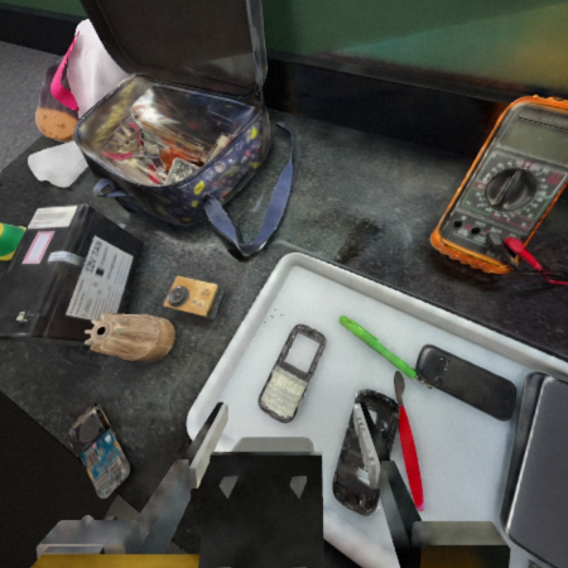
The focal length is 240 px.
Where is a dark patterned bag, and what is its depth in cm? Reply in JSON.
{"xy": [224, 51], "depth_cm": 33.0}
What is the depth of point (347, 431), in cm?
24.0
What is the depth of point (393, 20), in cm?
29.4
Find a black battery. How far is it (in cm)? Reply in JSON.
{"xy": [76, 259], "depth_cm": 26.6}
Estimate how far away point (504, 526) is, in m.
0.200
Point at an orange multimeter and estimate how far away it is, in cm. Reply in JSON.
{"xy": [552, 154], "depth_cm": 24.4}
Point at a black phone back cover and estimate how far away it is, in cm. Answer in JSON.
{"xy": [487, 394], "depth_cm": 24.5}
